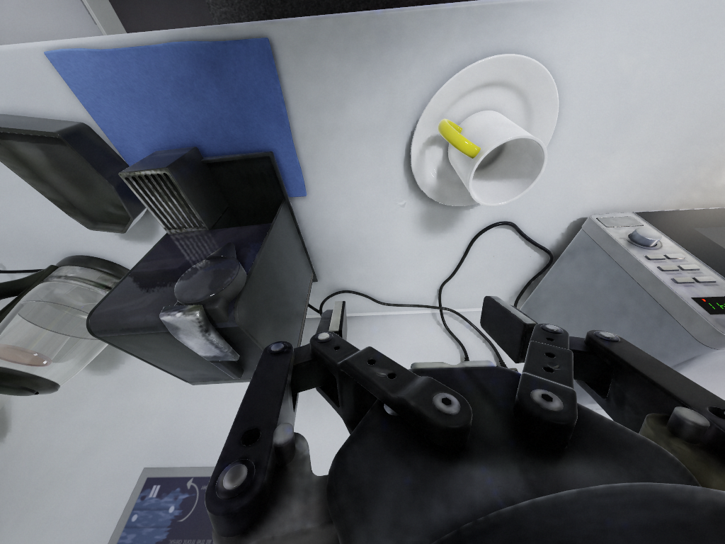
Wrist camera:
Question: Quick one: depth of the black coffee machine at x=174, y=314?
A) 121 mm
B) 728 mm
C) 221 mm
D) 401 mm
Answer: C

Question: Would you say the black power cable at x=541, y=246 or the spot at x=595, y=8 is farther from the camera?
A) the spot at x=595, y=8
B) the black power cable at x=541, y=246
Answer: B

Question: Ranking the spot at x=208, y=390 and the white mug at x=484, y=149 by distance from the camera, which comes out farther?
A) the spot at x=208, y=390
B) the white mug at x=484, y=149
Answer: A

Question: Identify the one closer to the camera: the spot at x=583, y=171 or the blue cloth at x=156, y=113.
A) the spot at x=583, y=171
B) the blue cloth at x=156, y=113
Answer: B

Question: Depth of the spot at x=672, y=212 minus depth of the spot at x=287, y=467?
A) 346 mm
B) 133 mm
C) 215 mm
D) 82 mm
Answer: A

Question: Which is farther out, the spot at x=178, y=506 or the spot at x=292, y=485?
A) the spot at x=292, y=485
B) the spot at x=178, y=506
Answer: B

